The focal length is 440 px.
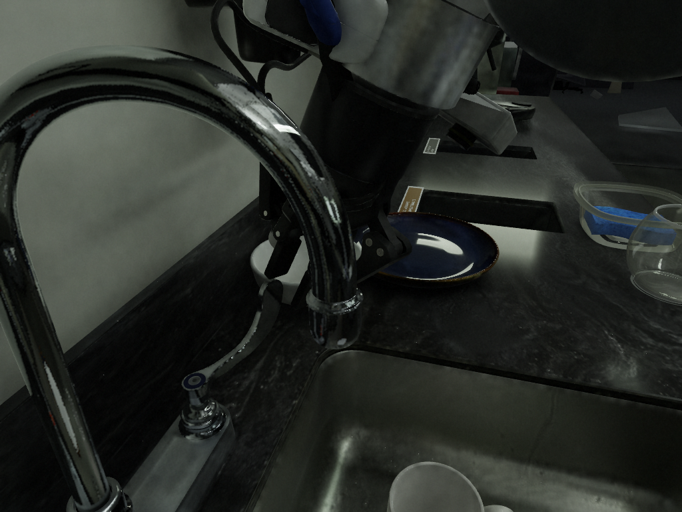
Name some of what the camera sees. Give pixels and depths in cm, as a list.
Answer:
- gooseneck faucet spout (97, 74): 13.2 cm
- faucet handle (268, 316): 38.2 cm

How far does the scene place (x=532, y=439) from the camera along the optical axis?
0.477 m

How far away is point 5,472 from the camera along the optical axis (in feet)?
0.845

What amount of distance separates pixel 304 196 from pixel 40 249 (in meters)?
0.218

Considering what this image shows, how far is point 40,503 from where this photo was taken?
0.935 feet

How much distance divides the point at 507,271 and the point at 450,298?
0.387ft

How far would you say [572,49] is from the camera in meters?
0.122

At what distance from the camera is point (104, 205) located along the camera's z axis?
12.57 inches

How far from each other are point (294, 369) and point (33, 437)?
21.8 cm

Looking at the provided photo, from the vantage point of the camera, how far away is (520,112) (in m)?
1.498

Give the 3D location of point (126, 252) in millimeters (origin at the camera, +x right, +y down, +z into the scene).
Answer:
(-169, -3, 348)

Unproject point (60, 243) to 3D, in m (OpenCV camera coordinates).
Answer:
(-0.182, -0.008, 0.287)

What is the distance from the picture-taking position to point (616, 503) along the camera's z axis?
463 millimetres

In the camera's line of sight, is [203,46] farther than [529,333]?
No

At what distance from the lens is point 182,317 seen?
417 millimetres

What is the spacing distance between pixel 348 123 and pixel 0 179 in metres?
0.160

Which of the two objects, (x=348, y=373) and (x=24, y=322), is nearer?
(x=24, y=322)

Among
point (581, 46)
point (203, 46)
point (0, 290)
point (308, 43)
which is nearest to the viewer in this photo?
point (581, 46)
